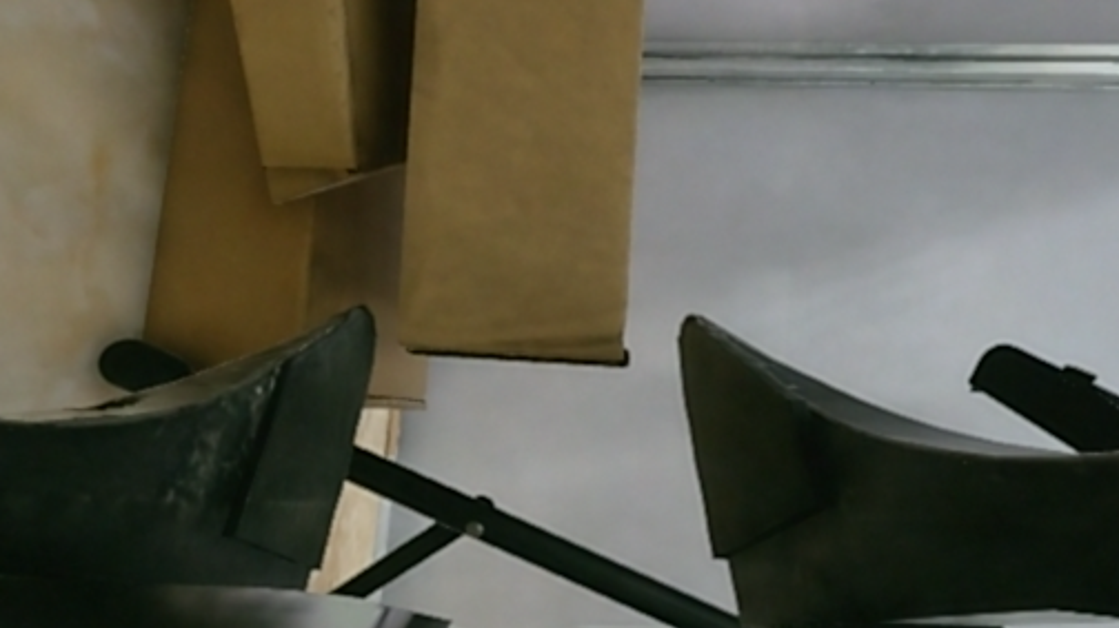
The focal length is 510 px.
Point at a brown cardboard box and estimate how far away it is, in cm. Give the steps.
Position in the image: (533, 109)
Opposite edges: (415, 27), (641, 38)
Size in pixels = sqrt((641 - 415)^2 + (38 - 27)^2) = 226 px
Physical size: about 6.1 cm
Depth = focal length * physical size / size in pixels = 510 * 6.1 / 226 = 13.8 cm
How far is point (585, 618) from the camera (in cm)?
46.4
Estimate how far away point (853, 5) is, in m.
0.458
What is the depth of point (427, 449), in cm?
49.7
